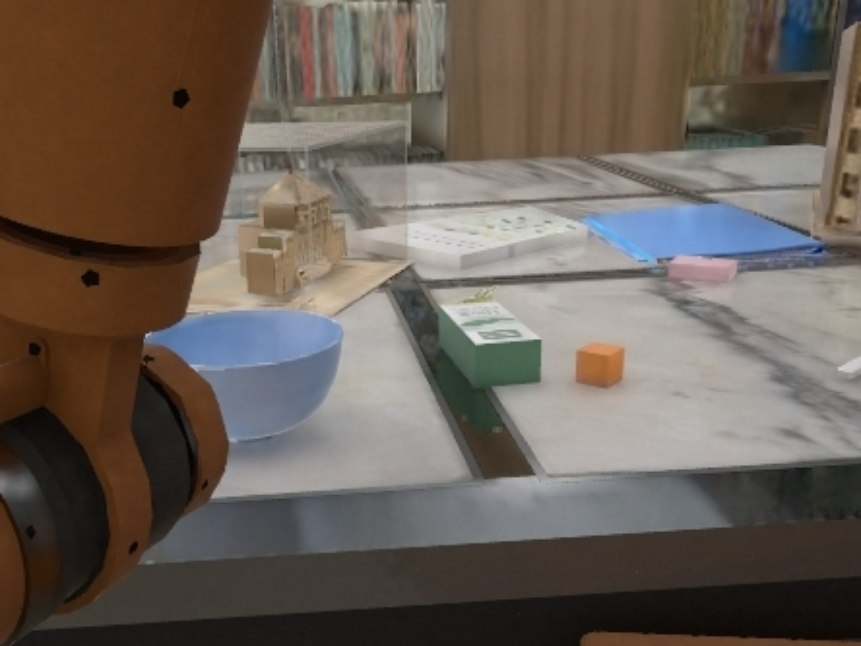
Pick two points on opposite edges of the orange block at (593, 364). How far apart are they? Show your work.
Physical size ~ 4.0 cm
Edge pixels: (575, 364), (624, 364)
Apparent size = 624 - 575 = 49 px
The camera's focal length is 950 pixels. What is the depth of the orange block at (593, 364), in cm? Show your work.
Depth = focal length * physical size / apparent size = 950 * 4.0 / 49 = 77.6 cm
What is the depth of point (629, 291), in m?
1.059
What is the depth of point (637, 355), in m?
0.848
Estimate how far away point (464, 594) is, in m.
0.558
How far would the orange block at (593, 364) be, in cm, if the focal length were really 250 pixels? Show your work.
Depth = focal length * physical size / apparent size = 250 * 4.0 / 49 = 20.4 cm
